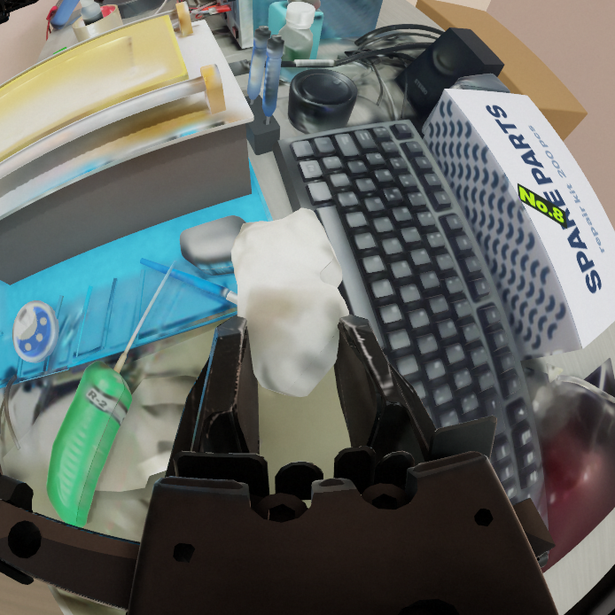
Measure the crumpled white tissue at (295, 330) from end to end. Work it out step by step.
Physical size ~ 5.4 cm
Opposite edges: (277, 219), (307, 395)
Apparent size = sqrt((307 - 277)**2 + (395 - 219)**2) = 179 px
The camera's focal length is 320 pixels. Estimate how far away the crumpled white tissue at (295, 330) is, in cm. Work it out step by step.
Distance = focal length * physical size / apparent size = 320 * 5.4 / 179 = 9.7 cm
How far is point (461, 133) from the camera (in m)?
0.231
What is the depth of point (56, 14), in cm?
37.6
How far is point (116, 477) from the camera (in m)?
0.183
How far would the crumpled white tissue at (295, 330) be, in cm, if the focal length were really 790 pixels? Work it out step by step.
Distance = focal length * physical size / apparent size = 790 * 5.4 / 179 = 23.8 cm
